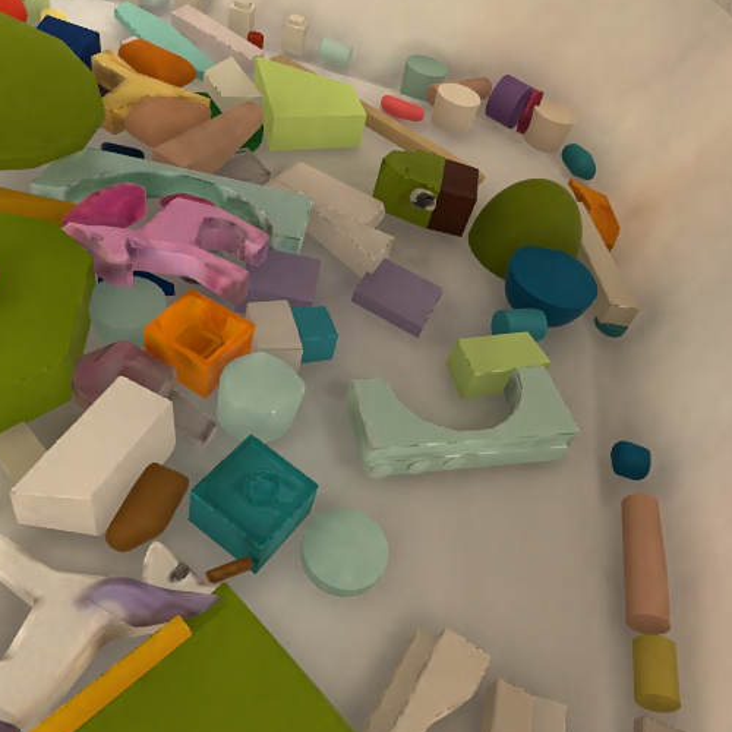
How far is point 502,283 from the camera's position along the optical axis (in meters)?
0.187

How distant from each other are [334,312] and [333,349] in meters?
0.018

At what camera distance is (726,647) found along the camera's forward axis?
0.116 m

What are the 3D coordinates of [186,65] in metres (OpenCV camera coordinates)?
(-0.054, -0.091, 0.201)

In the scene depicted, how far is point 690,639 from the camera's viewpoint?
124 millimetres

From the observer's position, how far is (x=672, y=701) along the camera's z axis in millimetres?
115

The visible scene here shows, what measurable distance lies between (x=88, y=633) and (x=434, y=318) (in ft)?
0.351

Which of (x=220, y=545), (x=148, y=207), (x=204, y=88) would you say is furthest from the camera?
(x=204, y=88)

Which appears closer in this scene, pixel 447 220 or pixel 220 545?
pixel 220 545

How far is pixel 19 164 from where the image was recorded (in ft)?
0.489

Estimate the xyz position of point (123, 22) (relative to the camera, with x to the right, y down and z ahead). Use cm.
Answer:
(-8.3, -11.8, 22.7)

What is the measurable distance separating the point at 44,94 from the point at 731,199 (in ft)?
0.560

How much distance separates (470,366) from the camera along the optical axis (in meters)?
0.149

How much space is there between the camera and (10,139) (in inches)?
5.86

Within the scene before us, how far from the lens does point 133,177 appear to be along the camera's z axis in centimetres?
16.3

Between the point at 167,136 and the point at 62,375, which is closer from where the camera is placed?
the point at 62,375

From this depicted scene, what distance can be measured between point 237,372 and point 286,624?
4.7cm
